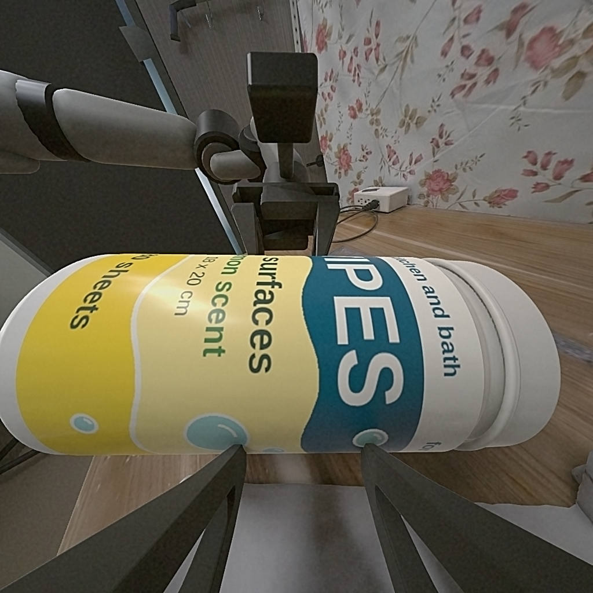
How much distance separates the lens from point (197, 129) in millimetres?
224

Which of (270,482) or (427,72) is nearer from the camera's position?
(270,482)

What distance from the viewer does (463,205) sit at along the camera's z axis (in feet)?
1.37

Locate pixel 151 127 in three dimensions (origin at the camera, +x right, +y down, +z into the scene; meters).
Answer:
(-0.159, -0.185, 0.204)

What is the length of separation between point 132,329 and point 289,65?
158 millimetres

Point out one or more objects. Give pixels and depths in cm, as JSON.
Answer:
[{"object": "white power outlet box", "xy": [386, 201], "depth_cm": 49.9}]

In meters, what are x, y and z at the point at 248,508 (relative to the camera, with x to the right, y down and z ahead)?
(-0.028, 0.122, 0.107)

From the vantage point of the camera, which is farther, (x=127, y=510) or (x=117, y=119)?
(x=117, y=119)

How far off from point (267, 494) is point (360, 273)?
5.96 inches

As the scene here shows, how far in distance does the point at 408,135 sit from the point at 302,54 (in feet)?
1.64

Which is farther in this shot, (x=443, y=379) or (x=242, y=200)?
(x=242, y=200)

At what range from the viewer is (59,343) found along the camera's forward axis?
2.58 inches

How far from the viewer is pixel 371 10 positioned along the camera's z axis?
15.29 inches

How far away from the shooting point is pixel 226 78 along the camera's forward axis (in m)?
1.18

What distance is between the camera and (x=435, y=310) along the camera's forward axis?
0.239ft

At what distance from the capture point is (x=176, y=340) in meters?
0.07

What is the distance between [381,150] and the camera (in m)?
0.53

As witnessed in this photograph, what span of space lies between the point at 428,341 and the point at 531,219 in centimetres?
47.8
